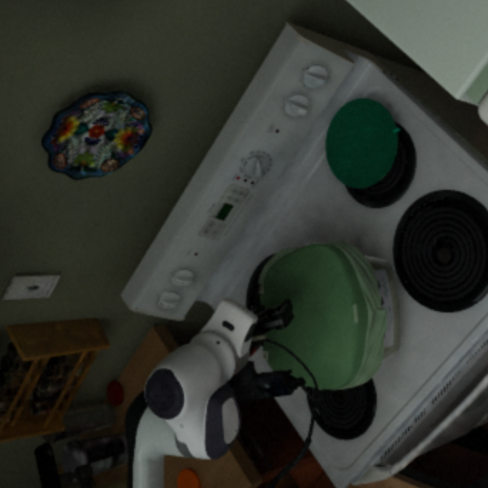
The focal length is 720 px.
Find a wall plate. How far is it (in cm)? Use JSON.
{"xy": [70, 147], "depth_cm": 137.5}
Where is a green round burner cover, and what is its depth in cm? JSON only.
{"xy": [361, 159], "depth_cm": 155.0}
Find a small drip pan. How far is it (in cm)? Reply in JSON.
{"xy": [391, 199], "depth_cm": 153.0}
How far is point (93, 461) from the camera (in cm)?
194.4
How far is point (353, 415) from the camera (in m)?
1.567
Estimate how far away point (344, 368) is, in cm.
133.5
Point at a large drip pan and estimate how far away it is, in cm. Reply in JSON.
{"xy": [484, 219], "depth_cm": 139.8}
